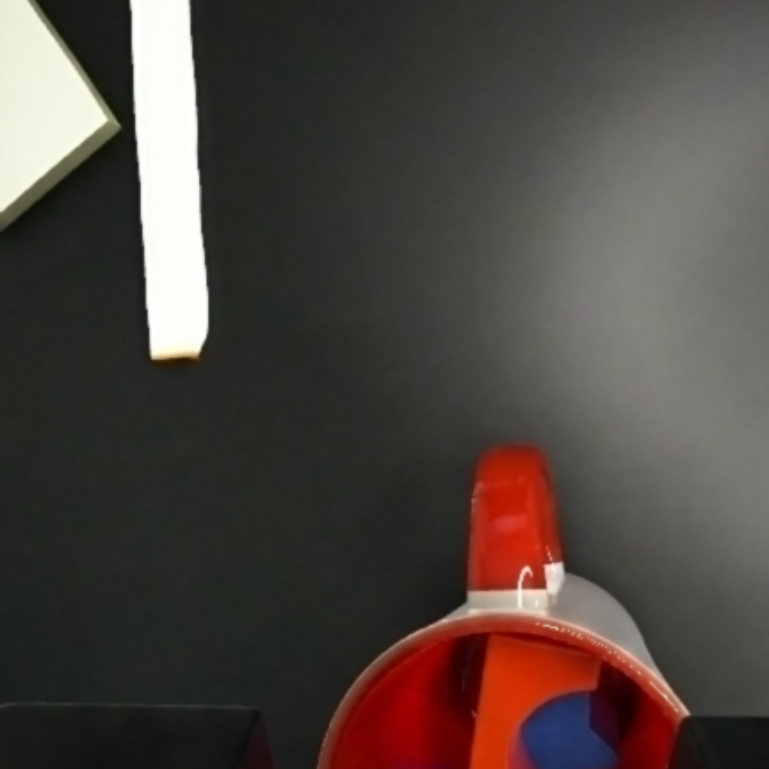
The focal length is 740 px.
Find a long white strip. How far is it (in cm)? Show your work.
Position in the image: (166, 79)
Edges: (139, 170), (197, 167)
Apparent size = √((197 - 139)² + (170 - 167)²) = 58 px
Real size ≈ 2.3 cm
Depth = focal length × real size / apparent size = 740 × 2.3 / 58 = 29.3 cm
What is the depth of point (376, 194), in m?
0.28
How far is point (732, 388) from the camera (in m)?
0.26
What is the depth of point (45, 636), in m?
0.31
